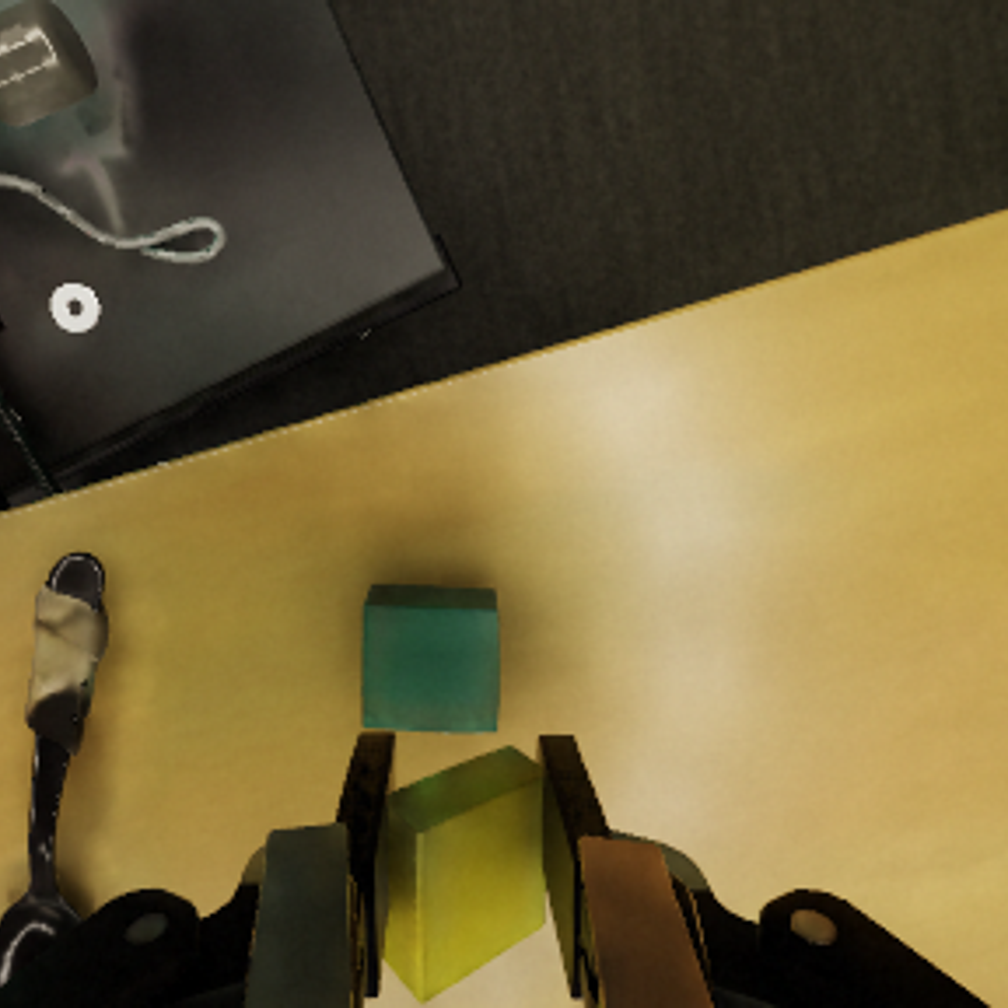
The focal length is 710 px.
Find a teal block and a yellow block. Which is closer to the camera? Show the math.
Teal block: at (442, 631), depth: about 17.7 cm
Yellow block: at (484, 852), depth: about 11.8 cm
Comparison: 11.8 < 17.7
Closer to the camera: yellow block
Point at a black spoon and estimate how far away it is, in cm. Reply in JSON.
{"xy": [68, 621], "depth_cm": 19.8}
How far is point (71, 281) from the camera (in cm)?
27.4
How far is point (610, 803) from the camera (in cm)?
21.1
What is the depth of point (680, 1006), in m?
0.064
